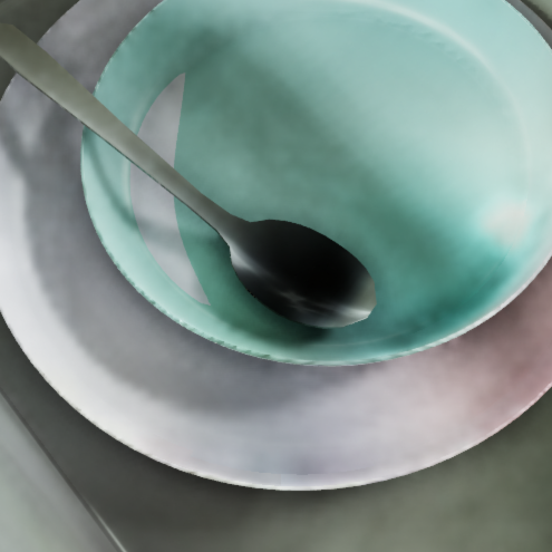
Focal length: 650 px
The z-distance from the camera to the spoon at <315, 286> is two hundred fifty millimetres.
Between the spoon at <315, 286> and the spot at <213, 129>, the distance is eighty-six millimetres.
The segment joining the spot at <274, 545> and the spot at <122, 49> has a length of two hundred two millimetres.
